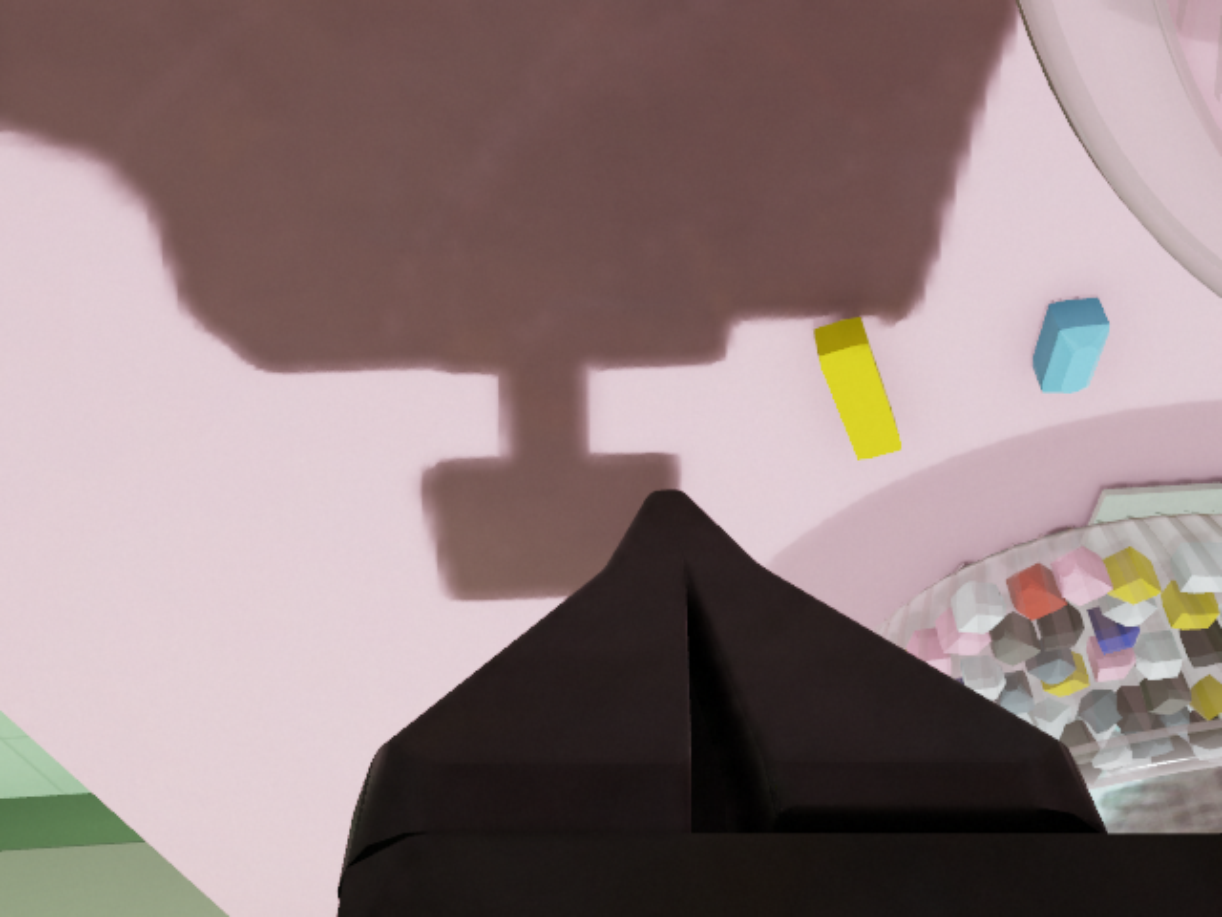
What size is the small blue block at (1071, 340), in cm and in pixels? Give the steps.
Actual size ≈ 1.5 cm
Edge pixels: (1071, 300), (1071, 393)
Size in pixels = 393 − 300 = 93 px
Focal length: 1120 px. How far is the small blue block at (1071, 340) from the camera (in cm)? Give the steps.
Distance = focal length × actual size / size in pixels = 1120 × 1.5 / 93 = 18.1 cm
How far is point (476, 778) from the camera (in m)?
0.065
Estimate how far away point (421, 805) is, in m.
0.063
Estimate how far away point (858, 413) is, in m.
0.183
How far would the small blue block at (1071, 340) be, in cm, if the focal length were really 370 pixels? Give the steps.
Distance = focal length × actual size / size in pixels = 370 × 1.5 / 93 = 6.0 cm
